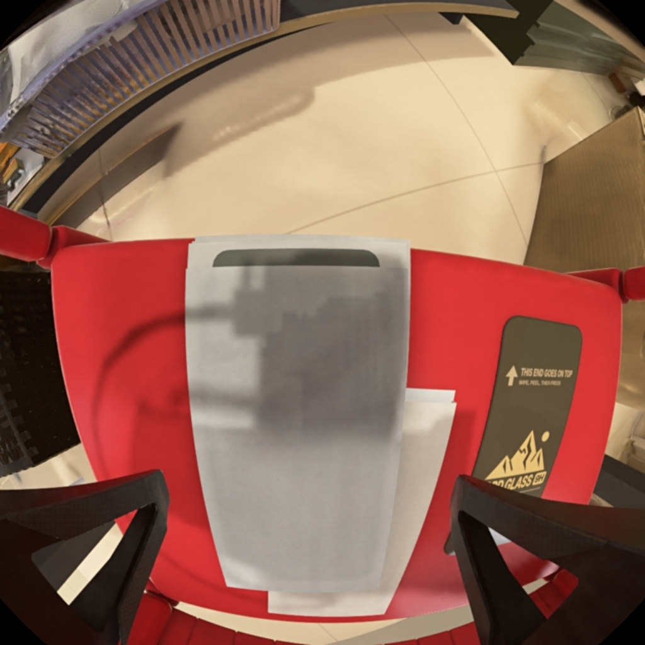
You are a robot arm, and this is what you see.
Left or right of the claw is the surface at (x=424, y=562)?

right

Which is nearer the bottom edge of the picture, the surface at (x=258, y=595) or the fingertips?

the surface at (x=258, y=595)

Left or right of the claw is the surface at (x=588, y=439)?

right

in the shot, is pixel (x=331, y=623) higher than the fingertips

no

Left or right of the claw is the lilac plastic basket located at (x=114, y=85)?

left

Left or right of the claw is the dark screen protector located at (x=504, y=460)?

right

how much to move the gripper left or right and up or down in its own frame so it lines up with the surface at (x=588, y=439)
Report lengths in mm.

right: 187; down: 31

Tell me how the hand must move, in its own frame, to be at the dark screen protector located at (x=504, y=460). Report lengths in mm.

right: 104; down: 25; forward: 44

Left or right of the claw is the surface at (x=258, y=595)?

left

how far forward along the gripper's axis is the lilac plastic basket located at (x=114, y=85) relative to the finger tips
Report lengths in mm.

174

